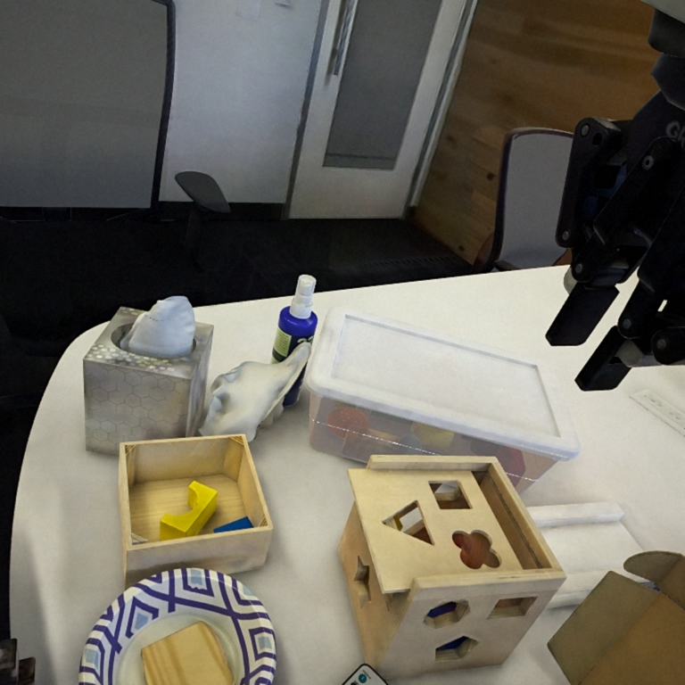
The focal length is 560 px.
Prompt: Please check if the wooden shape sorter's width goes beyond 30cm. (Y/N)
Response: N

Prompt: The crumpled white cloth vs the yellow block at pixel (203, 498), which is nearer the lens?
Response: yellow block

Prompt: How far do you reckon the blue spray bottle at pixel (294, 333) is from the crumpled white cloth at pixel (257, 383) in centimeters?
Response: 7.9

